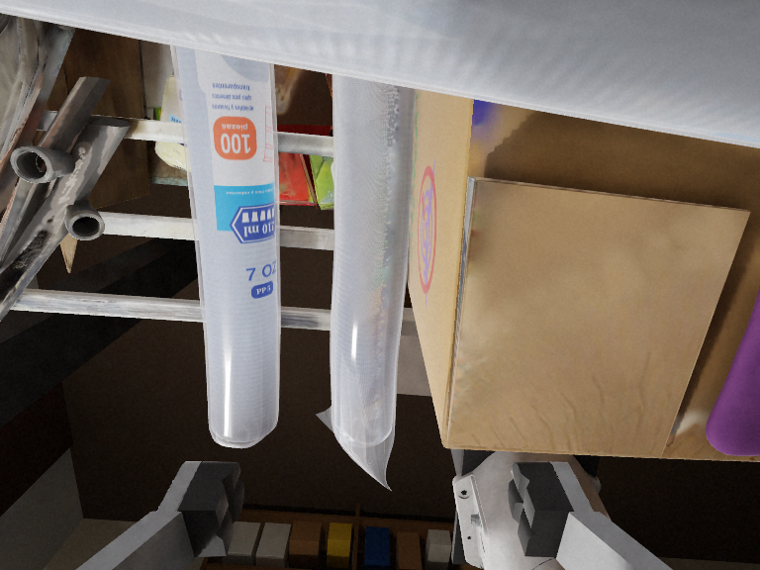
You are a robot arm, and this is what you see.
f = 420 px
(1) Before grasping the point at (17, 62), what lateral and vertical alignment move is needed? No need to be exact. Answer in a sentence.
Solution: Depth aside, aligning with the point at (17, 62) needs a move of 28 centimetres left and 12 centimetres up.
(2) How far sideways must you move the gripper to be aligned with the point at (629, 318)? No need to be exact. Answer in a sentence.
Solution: Laterally, the point at (629, 318) lies away from the gripper tips by 10 centimetres right.
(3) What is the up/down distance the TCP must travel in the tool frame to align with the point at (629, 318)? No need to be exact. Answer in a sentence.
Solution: The TCP, moving up or down in the tool frame to center on the point at (629, 318), needs to go 2 centimetres up.
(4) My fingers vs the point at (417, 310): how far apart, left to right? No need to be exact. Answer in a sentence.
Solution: The arm's lateral step to align the jaws with the point at (417, 310) is 3 centimetres right.
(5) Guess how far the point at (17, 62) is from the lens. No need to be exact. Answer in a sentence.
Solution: The point at (17, 62) lies at roughly 32 centimetres from the camera.
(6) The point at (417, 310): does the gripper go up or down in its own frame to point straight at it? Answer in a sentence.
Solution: In the gripper's own frame, pointing straight at the point at (417, 310) requires the gripper to move down.
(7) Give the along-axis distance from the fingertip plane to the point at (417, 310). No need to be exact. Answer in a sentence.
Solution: Projected onto the approach axis, the distance from the fingertips to the point at (417, 310) comes to 19 centimetres.
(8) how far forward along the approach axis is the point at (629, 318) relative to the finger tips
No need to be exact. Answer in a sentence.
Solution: The remaining forward travel before the fingers are even with the point at (629, 318) is 6 centimetres.
